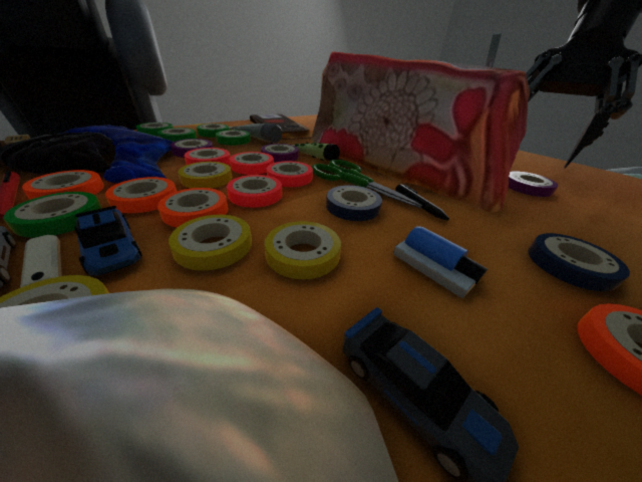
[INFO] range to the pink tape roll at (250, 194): 22.4 cm
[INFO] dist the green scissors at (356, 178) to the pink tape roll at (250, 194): 12.0 cm
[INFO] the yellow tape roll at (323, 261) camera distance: 15.4 cm
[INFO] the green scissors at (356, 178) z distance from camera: 27.7 cm
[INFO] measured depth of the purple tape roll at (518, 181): 29.1 cm
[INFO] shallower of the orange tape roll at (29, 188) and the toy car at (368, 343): The toy car
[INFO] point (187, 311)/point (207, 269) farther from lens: Point (207, 269)
